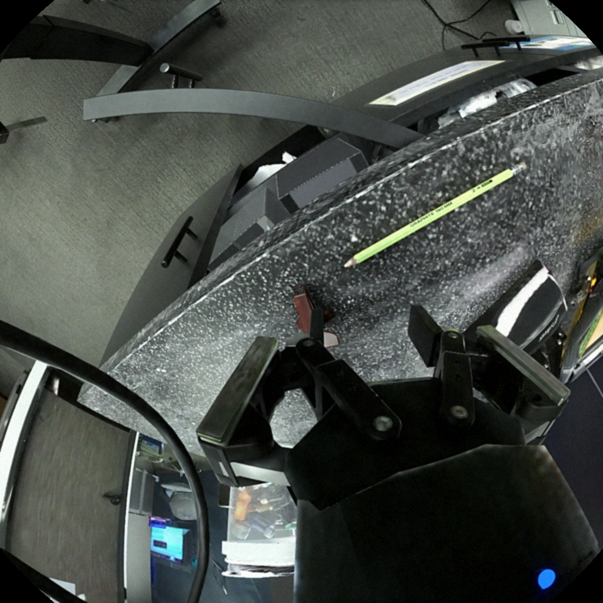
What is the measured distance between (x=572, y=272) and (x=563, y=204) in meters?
0.147

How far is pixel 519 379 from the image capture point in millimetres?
85

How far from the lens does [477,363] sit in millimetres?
113

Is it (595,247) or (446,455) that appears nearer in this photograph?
(446,455)

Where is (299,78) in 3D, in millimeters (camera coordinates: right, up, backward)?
(-7, 775, -706)

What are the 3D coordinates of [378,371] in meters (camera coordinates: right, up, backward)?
(0.099, -0.090, -0.327)

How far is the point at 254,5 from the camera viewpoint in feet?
1.610

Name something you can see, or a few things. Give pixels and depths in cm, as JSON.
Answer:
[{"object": "yellow-green pencil", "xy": [473, 195], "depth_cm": 16.8}, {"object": "open black cabinet door", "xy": [379, 127], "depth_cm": 17.3}]

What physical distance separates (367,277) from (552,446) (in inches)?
24.42

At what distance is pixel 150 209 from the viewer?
3.172 feet

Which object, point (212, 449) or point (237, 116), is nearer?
point (212, 449)

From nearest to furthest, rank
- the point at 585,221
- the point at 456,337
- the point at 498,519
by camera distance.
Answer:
the point at 498,519 → the point at 456,337 → the point at 585,221

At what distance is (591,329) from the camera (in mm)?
283

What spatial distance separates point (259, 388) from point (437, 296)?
216 mm

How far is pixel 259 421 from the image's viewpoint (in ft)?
0.260

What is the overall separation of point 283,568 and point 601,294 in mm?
634

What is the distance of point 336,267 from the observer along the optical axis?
21.3 cm

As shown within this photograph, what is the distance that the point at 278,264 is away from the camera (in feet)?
0.674
